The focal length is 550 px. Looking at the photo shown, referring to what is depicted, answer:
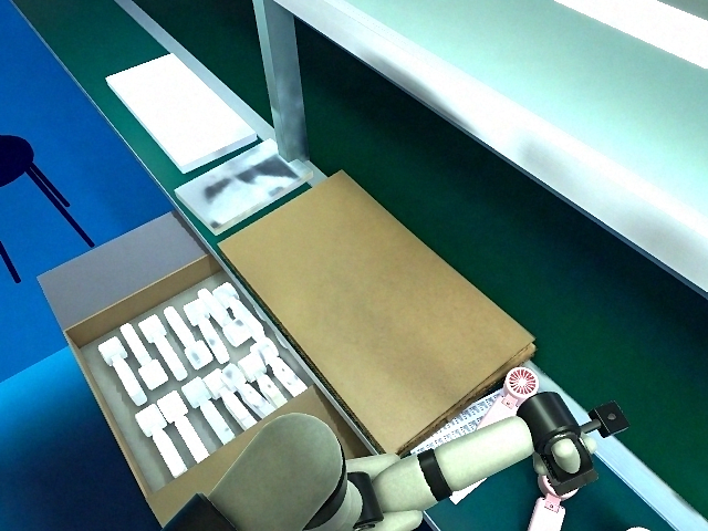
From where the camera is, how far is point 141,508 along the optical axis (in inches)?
67.32

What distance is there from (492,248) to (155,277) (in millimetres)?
834

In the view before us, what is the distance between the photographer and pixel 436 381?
1.07 m

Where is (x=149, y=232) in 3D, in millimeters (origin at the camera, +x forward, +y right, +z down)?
(1480, -550, -88)

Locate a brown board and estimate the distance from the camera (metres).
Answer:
(410, 326), 1.156 metres

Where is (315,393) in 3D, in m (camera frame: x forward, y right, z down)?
(1.157, -0.080, 0.269)

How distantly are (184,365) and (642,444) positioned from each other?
979mm

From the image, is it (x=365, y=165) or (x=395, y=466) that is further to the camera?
(x=365, y=165)

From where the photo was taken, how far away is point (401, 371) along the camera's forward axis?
108.8 centimetres

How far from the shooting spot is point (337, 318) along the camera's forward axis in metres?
1.17

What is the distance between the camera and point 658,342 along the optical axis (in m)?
1.16

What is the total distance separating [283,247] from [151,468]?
21.82 inches

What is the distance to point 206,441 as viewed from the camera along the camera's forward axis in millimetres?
1175

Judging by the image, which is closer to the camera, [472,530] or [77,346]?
[472,530]

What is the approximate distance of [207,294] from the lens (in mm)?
1358

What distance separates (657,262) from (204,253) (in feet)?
3.61

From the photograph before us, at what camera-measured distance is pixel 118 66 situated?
187.9cm

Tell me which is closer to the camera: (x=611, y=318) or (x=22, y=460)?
(x=611, y=318)
